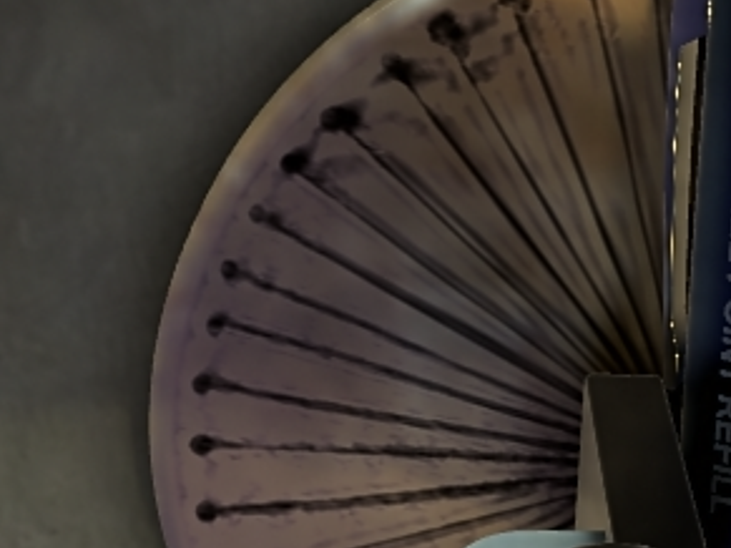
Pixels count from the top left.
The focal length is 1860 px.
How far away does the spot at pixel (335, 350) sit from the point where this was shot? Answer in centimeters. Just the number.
17.3
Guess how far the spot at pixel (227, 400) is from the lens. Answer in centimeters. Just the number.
17.6
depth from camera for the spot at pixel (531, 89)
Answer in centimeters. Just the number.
16.4
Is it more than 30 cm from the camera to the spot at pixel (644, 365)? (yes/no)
No.
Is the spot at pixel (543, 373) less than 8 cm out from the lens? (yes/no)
No.
